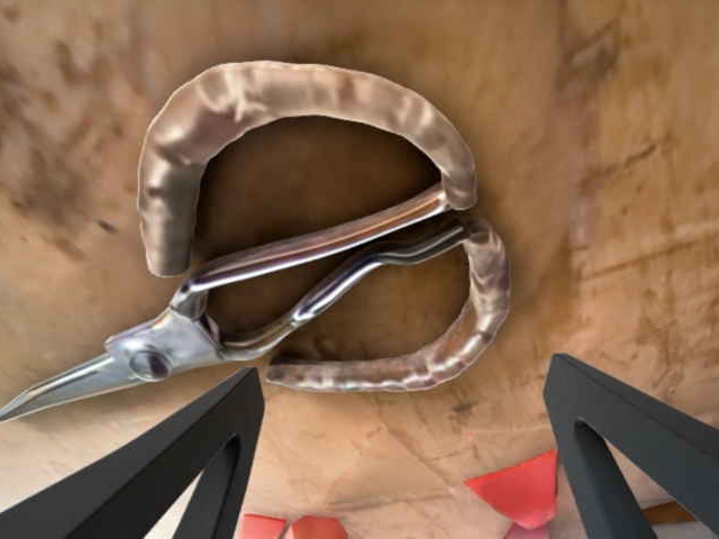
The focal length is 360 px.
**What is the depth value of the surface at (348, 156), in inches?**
Measured from the camera, the surface at (348, 156) is 4.3 in away.

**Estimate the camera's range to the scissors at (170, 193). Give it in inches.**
The scissors at (170, 193) lies at roughly 4.1 in from the camera.

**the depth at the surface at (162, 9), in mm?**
The distance between the lens and the surface at (162, 9) is 94 mm.

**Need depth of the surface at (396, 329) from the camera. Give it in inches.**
Looking through the camera, the surface at (396, 329) is about 5.7 in away.

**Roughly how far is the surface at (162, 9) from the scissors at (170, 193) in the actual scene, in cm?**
A straight line from the surface at (162, 9) to the scissors at (170, 193) would be 4.5 cm long.

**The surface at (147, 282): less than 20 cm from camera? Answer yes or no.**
Yes.

